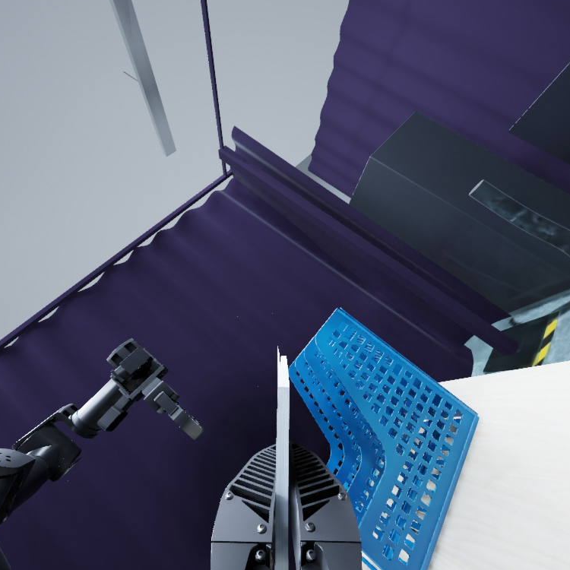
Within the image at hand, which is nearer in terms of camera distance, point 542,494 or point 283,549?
point 283,549

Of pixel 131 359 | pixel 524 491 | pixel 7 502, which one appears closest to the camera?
pixel 524 491

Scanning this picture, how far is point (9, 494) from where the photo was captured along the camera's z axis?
441 millimetres

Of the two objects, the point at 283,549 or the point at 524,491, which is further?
the point at 524,491

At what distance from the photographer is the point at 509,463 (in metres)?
0.33

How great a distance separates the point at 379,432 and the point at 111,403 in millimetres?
678

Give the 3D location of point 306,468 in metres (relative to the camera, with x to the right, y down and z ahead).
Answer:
(0.011, 0.093, 0.135)

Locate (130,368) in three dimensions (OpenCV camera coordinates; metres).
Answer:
(-0.383, 0.211, 0.669)

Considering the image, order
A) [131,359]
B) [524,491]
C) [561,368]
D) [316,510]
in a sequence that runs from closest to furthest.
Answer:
[316,510], [524,491], [561,368], [131,359]

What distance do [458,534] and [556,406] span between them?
0.20m

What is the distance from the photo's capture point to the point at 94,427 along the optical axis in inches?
27.40

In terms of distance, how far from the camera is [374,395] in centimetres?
41.9

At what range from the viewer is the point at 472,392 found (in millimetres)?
484

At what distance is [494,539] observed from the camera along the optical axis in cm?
28.8

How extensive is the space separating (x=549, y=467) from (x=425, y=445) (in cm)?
13.7

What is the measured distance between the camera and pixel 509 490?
0.31 metres

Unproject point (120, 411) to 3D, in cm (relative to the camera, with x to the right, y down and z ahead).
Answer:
(-37.8, 29.5, 61.9)

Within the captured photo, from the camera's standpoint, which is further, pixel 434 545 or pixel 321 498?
pixel 434 545

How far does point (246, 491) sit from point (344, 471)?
480 mm

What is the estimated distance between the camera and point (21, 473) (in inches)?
17.49

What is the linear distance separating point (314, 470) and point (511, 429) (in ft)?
1.24

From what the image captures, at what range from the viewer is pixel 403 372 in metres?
0.44

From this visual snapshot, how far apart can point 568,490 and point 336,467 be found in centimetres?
40.5
